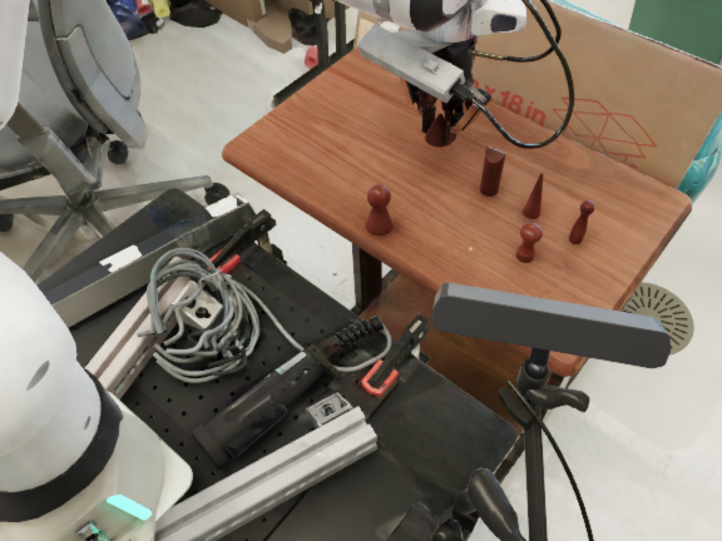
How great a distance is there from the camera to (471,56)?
788 mm

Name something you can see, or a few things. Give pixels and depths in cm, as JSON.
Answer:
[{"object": "tall brown cylinder", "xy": [494, 174], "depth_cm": 86.4}, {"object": "brown pawn", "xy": [380, 194], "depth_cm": 81.4}]

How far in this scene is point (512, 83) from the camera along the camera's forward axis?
1000mm

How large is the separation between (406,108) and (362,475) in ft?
1.906

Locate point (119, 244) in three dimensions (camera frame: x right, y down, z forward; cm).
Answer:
(-33.2, -3.5, 88.7)

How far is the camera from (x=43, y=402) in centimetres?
32.8

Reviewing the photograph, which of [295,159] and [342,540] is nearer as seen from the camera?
[342,540]

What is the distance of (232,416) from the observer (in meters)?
0.686

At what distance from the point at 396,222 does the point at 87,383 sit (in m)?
0.481

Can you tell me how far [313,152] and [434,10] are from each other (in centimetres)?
37.2

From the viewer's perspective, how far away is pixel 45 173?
1409 millimetres

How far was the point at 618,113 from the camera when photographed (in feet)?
3.001

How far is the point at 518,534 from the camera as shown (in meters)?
0.499

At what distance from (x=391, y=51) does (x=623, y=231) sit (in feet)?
1.275

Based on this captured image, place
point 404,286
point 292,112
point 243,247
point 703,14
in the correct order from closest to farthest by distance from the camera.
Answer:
point 243,247
point 292,112
point 404,286
point 703,14

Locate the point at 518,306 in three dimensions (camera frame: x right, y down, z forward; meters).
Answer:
(0.115, 0.026, 0.471)

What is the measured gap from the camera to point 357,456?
2.219 feet

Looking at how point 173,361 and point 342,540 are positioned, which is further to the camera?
point 173,361
